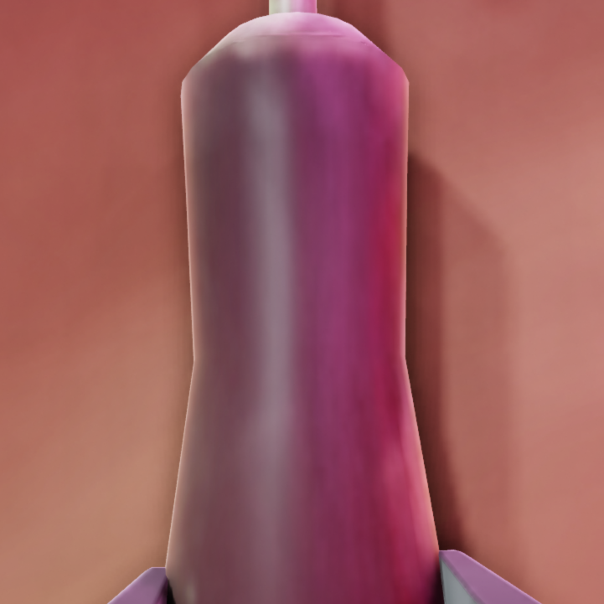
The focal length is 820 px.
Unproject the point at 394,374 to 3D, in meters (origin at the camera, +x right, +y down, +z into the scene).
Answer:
(0.010, 0.008, 0.093)

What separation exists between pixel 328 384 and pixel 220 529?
19mm

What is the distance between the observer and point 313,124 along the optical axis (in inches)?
3.66

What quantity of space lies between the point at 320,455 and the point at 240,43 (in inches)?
1.89

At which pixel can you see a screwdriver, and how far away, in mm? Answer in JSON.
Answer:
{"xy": [281, 425], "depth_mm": 86}

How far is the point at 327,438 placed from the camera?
86mm

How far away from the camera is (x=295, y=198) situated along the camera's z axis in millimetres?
91

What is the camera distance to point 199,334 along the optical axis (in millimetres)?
96

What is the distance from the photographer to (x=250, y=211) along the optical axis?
0.303 feet

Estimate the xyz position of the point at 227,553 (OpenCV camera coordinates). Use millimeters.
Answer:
(-8, 25, 83)

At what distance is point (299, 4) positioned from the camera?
0.357 feet

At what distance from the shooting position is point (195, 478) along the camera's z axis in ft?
0.293

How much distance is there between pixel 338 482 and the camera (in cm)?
8.4

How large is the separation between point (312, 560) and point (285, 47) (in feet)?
0.185
